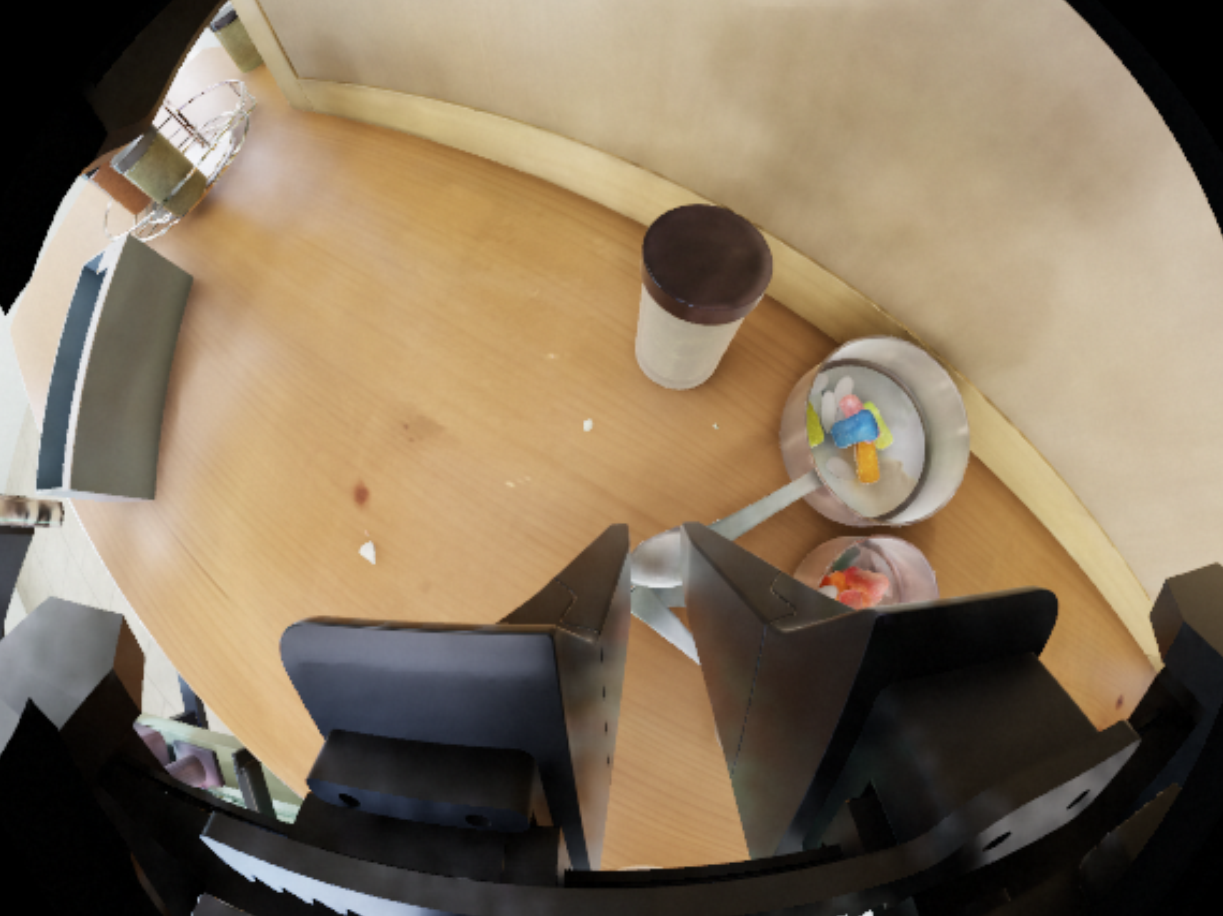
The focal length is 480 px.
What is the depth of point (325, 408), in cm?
22.1
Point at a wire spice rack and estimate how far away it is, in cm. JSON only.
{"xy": [215, 157], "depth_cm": 22.7}
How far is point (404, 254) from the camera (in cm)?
22.8
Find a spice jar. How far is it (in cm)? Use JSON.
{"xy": [666, 344], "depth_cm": 17.6}
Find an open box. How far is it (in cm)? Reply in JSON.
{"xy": [89, 430], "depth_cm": 15.2}
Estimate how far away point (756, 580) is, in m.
0.074
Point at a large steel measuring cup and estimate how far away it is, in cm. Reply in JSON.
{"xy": [904, 378], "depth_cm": 21.2}
